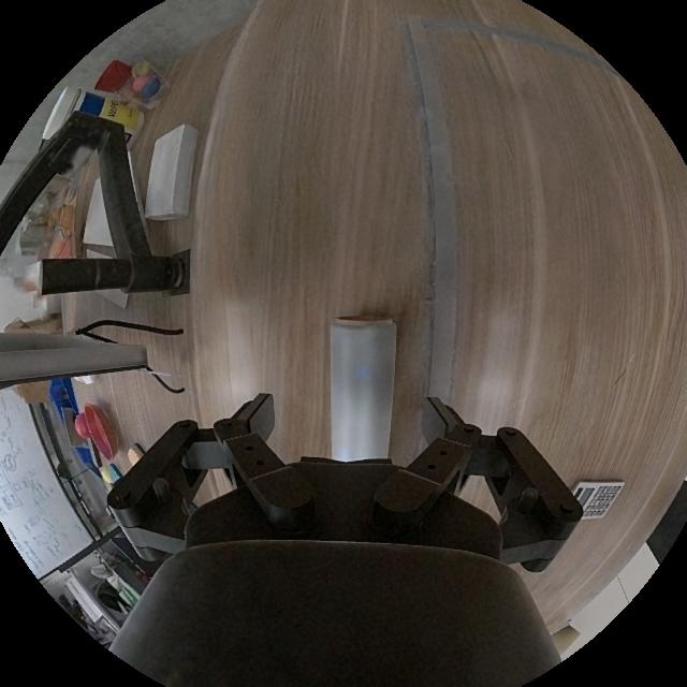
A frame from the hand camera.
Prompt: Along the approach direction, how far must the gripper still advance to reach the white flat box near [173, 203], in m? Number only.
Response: 0.14

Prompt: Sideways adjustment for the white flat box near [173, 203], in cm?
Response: 23 to the left

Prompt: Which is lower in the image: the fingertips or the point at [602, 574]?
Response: the point at [602, 574]

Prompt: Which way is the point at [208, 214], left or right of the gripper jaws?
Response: left

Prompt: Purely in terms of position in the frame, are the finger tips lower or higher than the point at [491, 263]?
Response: lower

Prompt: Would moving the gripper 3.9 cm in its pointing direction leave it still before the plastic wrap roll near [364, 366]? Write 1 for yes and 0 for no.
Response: 0

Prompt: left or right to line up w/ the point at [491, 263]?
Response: right

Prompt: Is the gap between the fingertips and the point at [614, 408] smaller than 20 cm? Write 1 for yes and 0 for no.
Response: 0

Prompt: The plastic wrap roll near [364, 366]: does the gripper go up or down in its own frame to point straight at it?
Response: up

